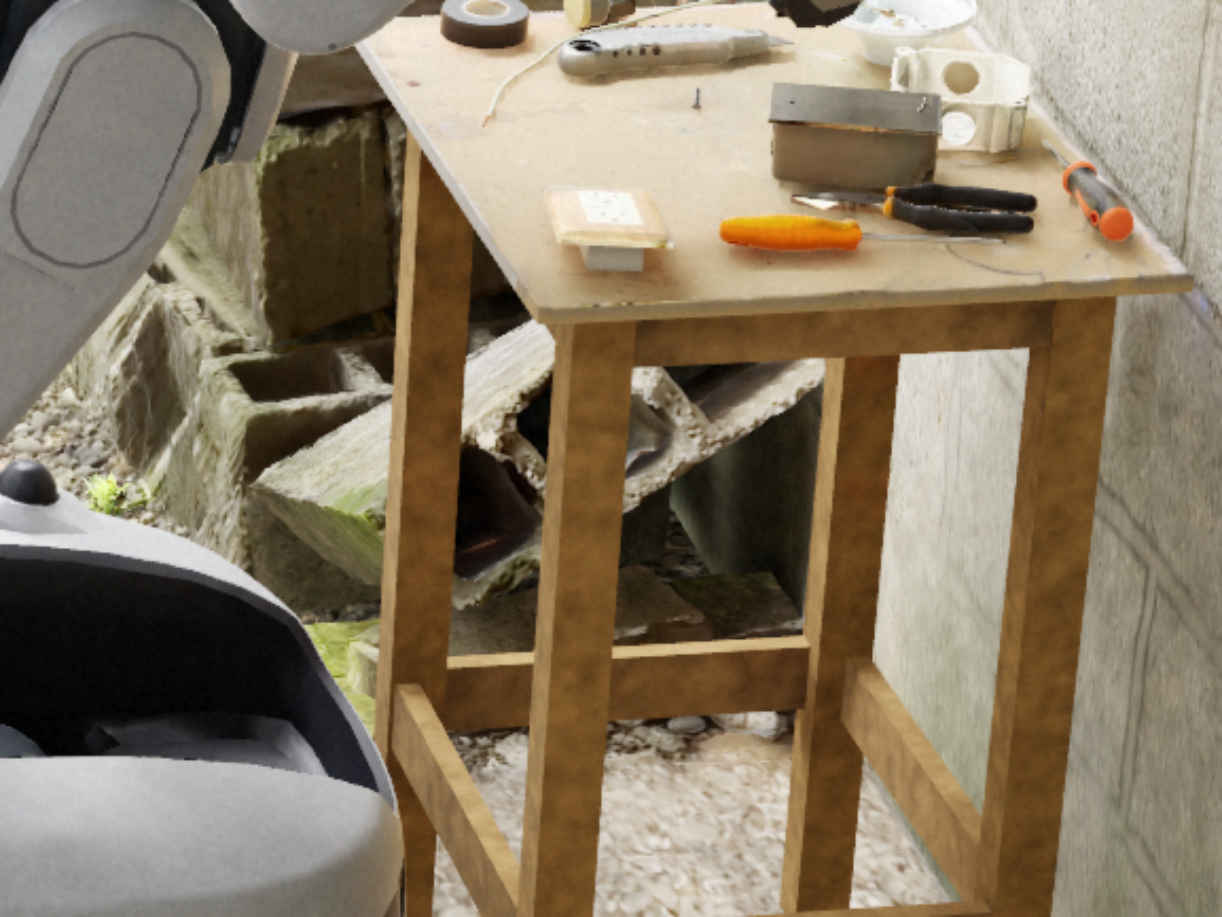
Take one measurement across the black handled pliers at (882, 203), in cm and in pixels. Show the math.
Actual span ≈ 15.0 cm
Endpoints: (790, 198), (1026, 211)
Apparent span = √((1026 - 790)² + (211 - 198)²) = 236 px
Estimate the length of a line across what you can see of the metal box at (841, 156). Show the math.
Actual span ≈ 10.5 cm
Endpoints: (771, 151), (935, 164)
Apparent span = √((935 - 771)² + (164 - 151)²) = 165 px
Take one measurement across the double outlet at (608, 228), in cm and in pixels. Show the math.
Actual span ≈ 7.3 cm
Endpoints: (553, 226), (670, 231)
Apparent span = √((670 - 553)² + (231 - 226)²) = 117 px
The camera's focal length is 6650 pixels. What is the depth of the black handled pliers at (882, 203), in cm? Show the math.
Distance = focal length × actual span / apparent span = 6650 × 15.0 / 236 = 422.7 cm
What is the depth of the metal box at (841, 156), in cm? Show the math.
Distance = focal length × actual span / apparent span = 6650 × 10.5 / 165 = 423.2 cm
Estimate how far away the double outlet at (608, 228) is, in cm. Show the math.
Distance = focal length × actual span / apparent span = 6650 × 7.3 / 117 = 414.9 cm
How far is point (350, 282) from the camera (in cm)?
537.9
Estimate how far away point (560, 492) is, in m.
4.174
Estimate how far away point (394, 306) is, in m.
5.417
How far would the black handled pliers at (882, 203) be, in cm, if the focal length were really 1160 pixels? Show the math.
Distance = focal length × actual span / apparent span = 1160 × 15.0 / 236 = 73.7 cm
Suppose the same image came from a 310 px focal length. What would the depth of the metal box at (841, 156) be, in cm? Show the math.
Distance = focal length × actual span / apparent span = 310 × 10.5 / 165 = 19.7 cm
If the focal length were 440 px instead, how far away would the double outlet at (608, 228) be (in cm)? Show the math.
Distance = focal length × actual span / apparent span = 440 × 7.3 / 117 = 27.5 cm
